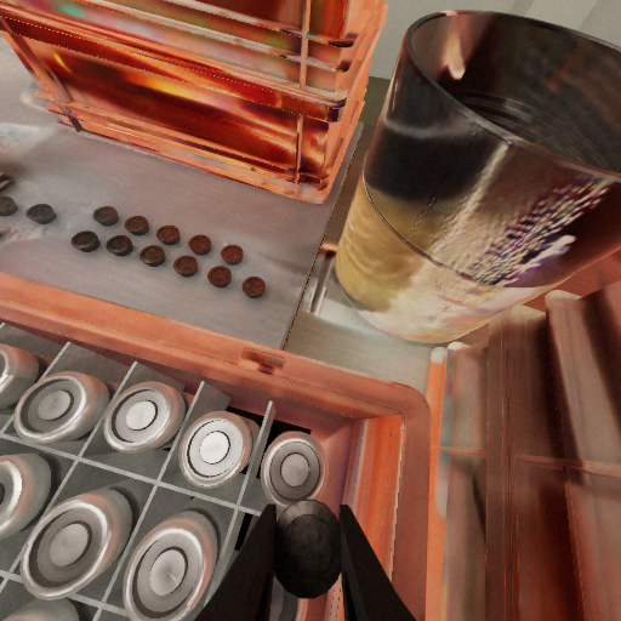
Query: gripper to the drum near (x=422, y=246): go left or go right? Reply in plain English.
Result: The side of the gripper that the drum near (x=422, y=246) is on is the right.
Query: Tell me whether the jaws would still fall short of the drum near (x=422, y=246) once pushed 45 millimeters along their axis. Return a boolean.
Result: true
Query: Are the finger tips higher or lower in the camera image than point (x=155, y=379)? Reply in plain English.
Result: The finger tips are lower in the camera image.
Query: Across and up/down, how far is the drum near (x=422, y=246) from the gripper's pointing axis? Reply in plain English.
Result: Aligning the claw with the drum near (x=422, y=246) in the tool frame takes 73 millimeters right and 97 millimeters up.
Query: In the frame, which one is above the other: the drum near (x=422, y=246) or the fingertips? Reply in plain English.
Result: In the frame, the drum near (x=422, y=246) is above the fingertips.
